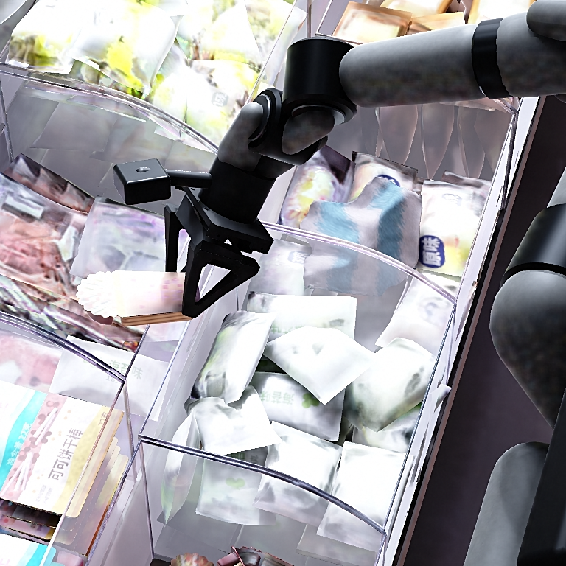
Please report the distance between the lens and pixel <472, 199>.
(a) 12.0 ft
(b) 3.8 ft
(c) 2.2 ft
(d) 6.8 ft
(d)
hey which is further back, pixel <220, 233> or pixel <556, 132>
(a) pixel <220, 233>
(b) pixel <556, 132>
(b)
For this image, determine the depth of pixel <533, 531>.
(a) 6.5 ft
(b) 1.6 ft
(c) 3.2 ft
(c)
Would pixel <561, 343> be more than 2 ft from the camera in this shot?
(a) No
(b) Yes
(b)
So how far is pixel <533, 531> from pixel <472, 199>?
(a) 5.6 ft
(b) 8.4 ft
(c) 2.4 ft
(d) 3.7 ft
(d)
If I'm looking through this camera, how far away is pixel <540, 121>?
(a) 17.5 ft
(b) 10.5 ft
(b)
